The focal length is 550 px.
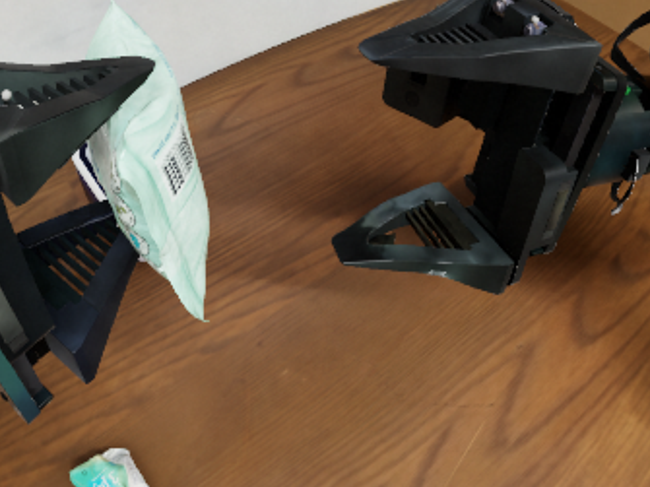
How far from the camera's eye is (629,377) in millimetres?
453

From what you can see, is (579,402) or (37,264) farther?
(579,402)

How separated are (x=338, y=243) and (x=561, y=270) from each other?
0.368m

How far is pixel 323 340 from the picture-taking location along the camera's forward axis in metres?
0.487

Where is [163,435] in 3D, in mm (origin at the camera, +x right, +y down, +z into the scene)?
(-139, 159, 434)

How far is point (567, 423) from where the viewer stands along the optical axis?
16.95 inches

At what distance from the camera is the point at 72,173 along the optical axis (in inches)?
24.07

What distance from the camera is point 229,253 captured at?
1.786 ft

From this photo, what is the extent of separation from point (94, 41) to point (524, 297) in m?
0.445

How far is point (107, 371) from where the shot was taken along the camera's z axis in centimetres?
46.8

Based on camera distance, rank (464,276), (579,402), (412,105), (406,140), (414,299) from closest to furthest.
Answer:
(464,276) < (412,105) < (579,402) < (414,299) < (406,140)

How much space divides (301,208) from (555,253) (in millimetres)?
272

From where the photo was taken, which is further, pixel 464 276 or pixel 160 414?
pixel 160 414

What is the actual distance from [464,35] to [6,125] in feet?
0.519

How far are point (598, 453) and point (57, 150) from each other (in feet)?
1.508

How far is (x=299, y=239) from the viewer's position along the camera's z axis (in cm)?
55.4

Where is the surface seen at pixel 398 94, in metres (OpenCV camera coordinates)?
(0.039, -0.082, 0.295)

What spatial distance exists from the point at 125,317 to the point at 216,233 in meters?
0.126

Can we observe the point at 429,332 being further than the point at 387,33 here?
Yes

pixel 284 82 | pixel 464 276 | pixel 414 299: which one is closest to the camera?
pixel 464 276

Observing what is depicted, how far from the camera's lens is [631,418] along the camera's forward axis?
42.8cm

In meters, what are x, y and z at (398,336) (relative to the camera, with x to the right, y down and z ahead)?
(0.065, 0.084, 0.489)

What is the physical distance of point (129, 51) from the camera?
19.0 cm
